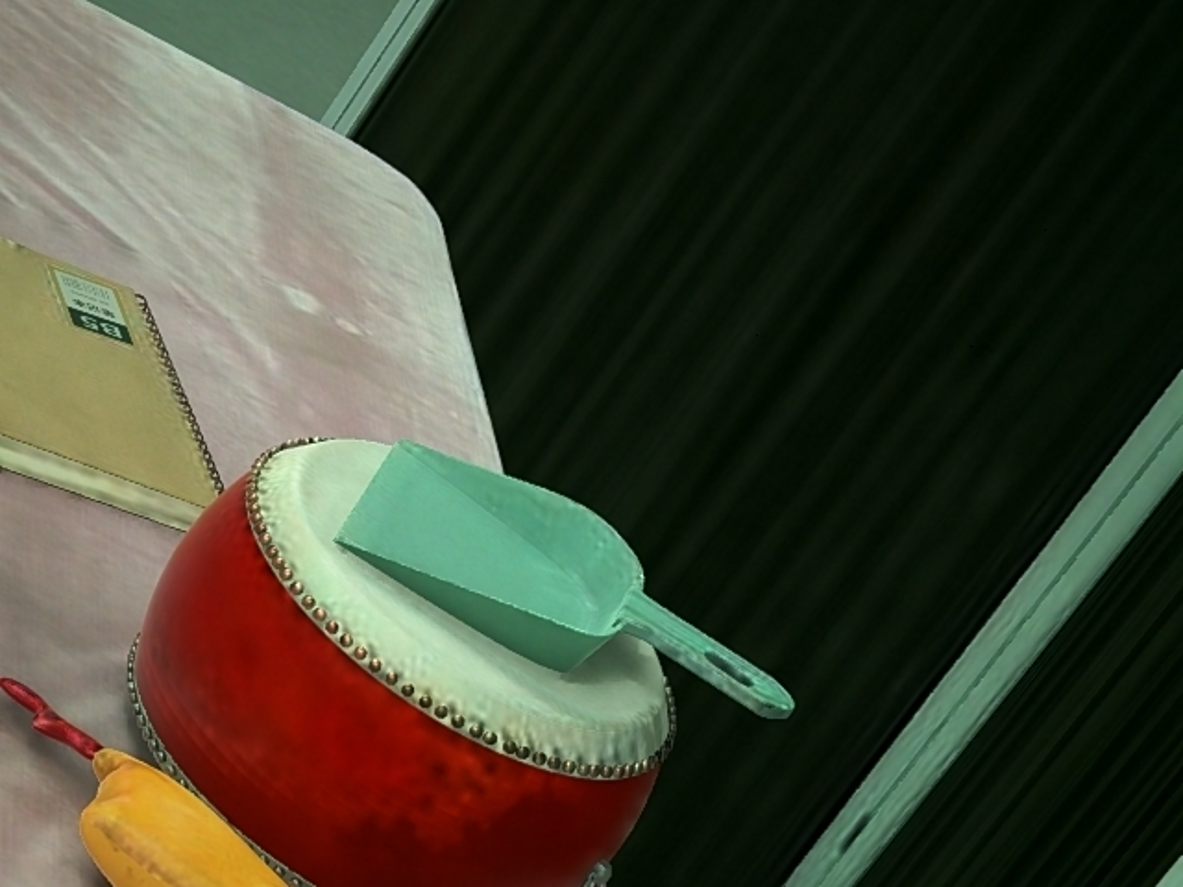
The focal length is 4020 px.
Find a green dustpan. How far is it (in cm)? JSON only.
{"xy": [500, 549], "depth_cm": 175.5}
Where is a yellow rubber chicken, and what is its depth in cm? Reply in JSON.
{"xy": [156, 814], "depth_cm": 158.6}
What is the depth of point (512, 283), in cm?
271.5
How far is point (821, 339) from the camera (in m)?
2.719
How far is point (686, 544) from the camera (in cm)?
278.5
